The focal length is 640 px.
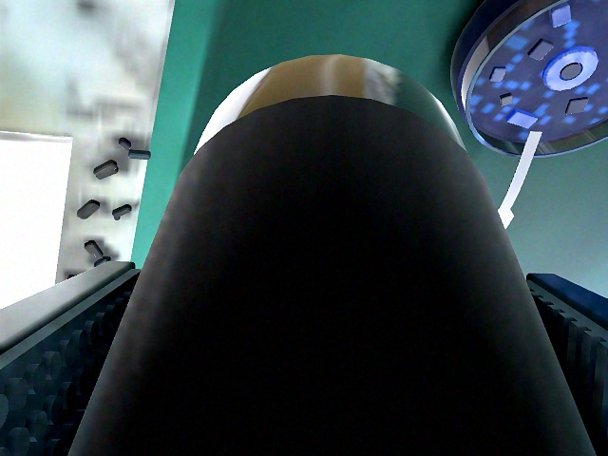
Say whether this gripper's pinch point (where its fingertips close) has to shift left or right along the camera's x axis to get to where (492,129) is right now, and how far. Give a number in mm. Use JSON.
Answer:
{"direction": "right", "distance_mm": 56}

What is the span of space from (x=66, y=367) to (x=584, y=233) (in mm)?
266

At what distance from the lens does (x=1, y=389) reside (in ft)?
0.201

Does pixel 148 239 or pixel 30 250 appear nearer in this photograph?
pixel 30 250

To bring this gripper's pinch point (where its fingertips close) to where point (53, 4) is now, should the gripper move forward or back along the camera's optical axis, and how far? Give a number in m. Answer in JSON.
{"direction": "forward", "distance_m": 0.034}

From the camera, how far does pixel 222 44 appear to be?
0.600ft

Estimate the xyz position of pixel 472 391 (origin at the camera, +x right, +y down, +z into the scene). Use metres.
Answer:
(0.014, 0.014, 0.055)

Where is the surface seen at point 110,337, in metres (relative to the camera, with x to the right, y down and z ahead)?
(-0.028, 0.016, 0.093)

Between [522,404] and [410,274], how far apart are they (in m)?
0.017

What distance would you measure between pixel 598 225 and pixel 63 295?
0.261m

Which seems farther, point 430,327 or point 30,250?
point 30,250

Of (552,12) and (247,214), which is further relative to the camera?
(552,12)

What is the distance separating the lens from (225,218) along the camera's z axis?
79mm

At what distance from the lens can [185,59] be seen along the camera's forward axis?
186 millimetres

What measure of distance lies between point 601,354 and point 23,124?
0.521 ft

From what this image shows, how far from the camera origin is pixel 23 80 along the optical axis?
0.542ft

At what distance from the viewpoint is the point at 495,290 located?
0.235 ft

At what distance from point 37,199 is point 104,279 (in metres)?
0.118

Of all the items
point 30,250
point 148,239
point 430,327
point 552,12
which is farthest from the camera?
point 148,239

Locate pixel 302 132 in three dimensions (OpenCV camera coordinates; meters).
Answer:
(0.000, -0.014, 0.093)

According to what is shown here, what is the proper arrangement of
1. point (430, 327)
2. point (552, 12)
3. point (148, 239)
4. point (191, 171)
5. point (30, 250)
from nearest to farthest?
point (430, 327) < point (191, 171) < point (552, 12) < point (30, 250) < point (148, 239)

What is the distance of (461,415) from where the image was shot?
0.052m

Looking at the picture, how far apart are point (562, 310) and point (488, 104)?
11.9cm

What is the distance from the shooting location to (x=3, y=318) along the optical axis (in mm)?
74

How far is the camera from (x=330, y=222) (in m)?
0.072

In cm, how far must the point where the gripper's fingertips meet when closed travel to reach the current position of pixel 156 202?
13.8

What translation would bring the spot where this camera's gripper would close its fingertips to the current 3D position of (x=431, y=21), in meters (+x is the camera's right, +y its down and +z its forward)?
(0.033, -0.078, 0.071)
